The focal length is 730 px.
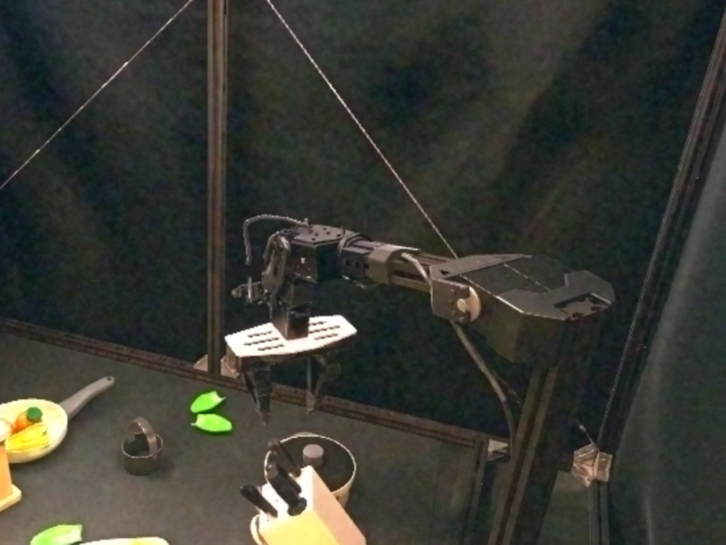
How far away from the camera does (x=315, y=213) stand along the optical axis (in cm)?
102.2

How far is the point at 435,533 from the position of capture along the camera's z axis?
0.925 metres

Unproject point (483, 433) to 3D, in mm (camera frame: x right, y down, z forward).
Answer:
(181, 242, 1090)

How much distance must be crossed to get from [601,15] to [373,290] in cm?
46.0

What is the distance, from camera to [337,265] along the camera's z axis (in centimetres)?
69.4

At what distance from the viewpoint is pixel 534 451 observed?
0.534 metres

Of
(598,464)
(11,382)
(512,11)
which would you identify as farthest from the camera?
(11,382)

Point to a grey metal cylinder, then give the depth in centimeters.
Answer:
(151, 464), 96.0 centimeters

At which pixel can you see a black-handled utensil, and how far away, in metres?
(298, 508), 0.756 metres

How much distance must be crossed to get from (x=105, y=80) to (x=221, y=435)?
534 mm

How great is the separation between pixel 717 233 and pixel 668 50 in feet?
0.793

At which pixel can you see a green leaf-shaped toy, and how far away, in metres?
[64,536], 0.854 metres

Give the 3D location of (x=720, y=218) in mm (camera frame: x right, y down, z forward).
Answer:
(345, -52, 711)

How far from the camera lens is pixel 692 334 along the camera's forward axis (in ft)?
2.424

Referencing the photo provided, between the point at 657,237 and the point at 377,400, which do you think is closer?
the point at 657,237

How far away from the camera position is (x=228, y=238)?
1.075m

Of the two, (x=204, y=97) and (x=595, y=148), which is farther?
(x=204, y=97)

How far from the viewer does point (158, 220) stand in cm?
109.3

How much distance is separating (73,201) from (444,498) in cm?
71.1

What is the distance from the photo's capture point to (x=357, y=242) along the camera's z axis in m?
0.693
